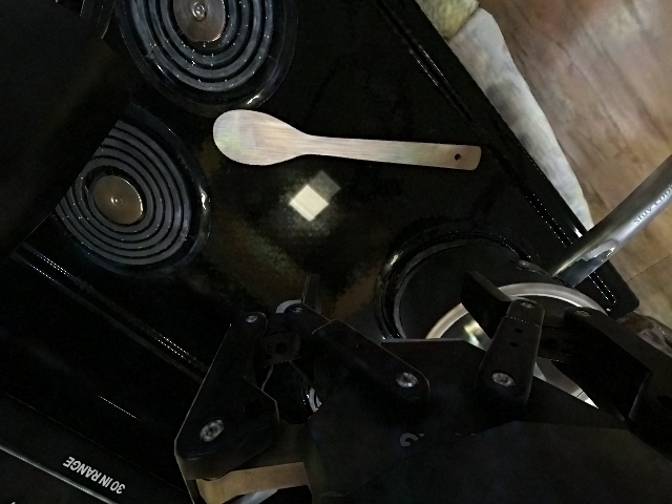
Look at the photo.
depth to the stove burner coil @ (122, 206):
33.7 centimeters
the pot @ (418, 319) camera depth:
27.3 centimeters
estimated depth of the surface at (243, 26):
25.8 centimeters
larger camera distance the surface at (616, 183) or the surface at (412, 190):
the surface at (616, 183)
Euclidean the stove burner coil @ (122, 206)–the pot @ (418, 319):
38.9 centimeters
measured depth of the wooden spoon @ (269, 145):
30.4 centimeters
